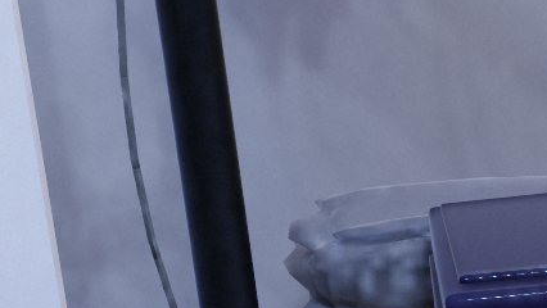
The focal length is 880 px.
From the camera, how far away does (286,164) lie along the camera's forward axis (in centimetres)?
141.4

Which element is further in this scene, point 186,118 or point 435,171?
point 435,171

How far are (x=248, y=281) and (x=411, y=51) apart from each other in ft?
3.857

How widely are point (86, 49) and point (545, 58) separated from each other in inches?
34.52

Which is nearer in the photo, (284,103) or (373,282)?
(373,282)

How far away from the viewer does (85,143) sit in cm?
126.7

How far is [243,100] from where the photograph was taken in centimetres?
137.5

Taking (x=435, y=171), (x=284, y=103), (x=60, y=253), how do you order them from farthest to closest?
1. (x=435, y=171)
2. (x=284, y=103)
3. (x=60, y=253)

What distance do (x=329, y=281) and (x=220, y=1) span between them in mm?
611

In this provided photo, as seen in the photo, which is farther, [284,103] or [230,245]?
[284,103]

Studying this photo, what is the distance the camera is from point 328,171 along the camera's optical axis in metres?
1.449

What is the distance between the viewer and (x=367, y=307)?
0.880 m

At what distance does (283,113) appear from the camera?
140.7 cm

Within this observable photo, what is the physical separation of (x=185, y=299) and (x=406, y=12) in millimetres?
614

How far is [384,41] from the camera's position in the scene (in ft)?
4.881

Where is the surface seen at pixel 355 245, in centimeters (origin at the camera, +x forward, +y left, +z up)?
(88.6, -8.3, -9.3)

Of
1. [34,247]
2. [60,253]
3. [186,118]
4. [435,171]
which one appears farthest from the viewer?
[435,171]

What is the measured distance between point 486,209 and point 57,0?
744 millimetres

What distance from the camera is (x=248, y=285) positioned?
0.389 metres

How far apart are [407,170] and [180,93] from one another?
1178mm

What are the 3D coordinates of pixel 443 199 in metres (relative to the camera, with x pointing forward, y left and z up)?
(0.990, -0.193, -0.052)

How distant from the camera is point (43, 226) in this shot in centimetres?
53.3

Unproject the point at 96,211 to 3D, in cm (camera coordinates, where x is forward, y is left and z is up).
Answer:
(127.9, 25.6, -8.3)
